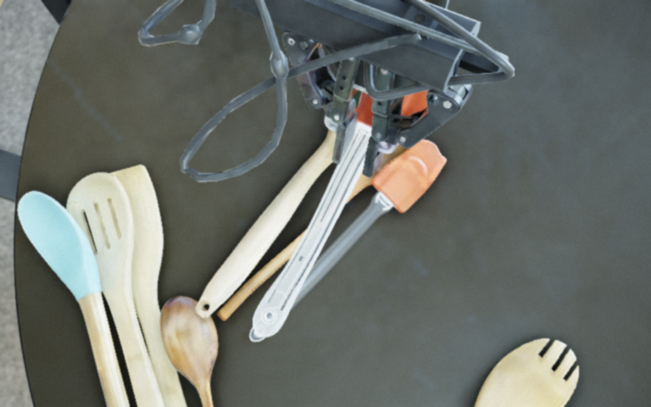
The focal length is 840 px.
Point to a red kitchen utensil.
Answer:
[297, 265]

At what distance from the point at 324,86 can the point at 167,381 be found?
0.27 metres

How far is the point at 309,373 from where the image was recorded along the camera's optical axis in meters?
0.68

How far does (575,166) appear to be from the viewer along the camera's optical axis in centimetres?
71.3

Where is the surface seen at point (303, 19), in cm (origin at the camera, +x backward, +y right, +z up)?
(-45.2, -1.2, 9.9)

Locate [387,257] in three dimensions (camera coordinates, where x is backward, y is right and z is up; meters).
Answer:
(-0.700, 0.052, -0.045)

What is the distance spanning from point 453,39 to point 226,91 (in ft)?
1.17

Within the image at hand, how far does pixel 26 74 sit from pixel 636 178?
48.90 inches

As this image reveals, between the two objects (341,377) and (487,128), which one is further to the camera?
(487,128)

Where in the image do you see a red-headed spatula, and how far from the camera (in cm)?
[419,175], 70.4 cm

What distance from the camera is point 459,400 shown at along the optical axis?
2.182 feet

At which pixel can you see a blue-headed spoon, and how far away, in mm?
(69,246), 695 mm

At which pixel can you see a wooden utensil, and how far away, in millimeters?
(508,388), 660 millimeters

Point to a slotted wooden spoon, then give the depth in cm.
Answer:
(136,355), 67.1 cm

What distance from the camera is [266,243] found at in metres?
0.69

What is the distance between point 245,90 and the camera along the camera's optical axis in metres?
0.75

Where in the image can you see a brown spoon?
(179, 328)

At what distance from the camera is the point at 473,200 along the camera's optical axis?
70.9cm

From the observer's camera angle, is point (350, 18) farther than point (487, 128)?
No

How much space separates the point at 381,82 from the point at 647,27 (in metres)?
0.32

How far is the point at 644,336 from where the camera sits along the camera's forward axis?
0.67 meters

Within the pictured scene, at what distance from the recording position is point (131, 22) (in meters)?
0.77
